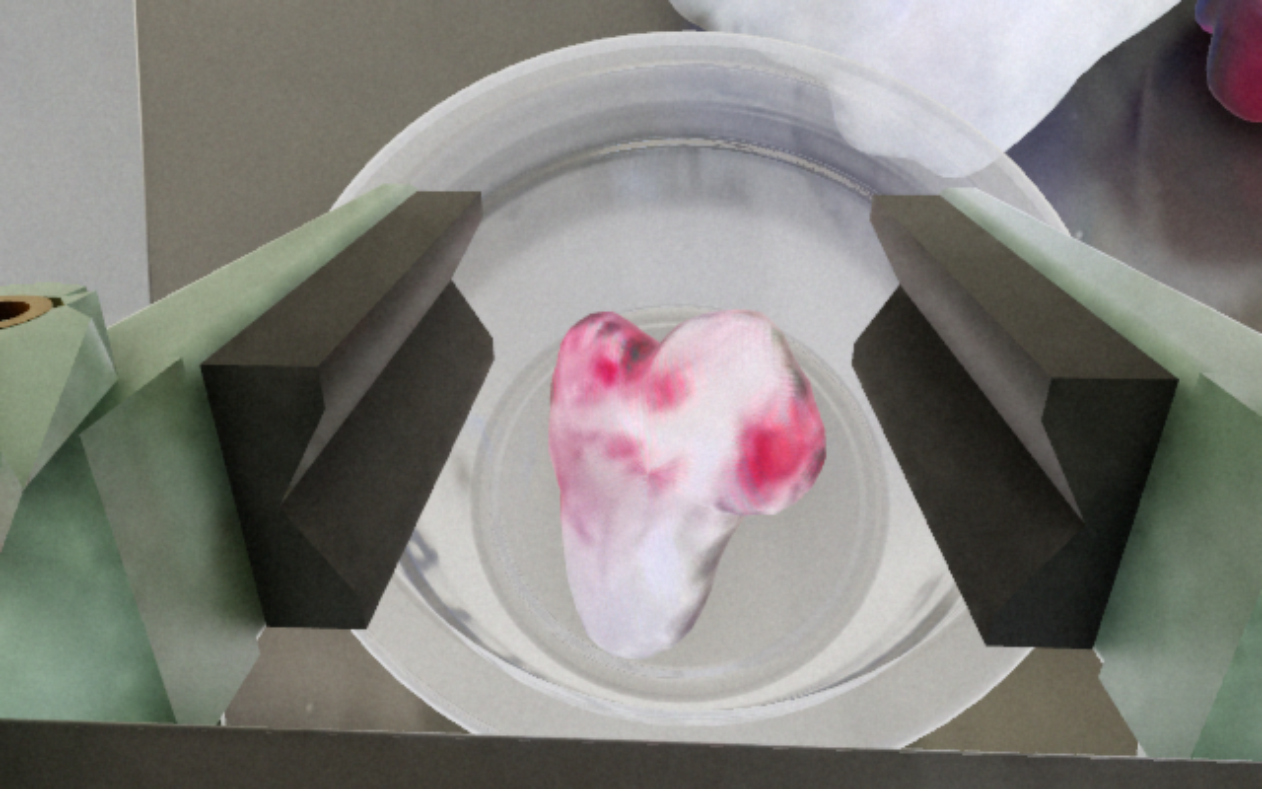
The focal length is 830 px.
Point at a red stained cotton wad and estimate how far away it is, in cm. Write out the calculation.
Position in the image: (740, 440)
Endpoints: (685, 321), (690, 630)
Apparent size = sqrt((690 - 685)^2 + (630 - 321)^2) = 309 px
Actual size: about 5.0 cm
Distance from the camera = focal length * actual size / apparent size = 830 * 5.0 / 309 = 13.4 cm
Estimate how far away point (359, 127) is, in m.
0.182
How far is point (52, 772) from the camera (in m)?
0.024
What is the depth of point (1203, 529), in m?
0.047
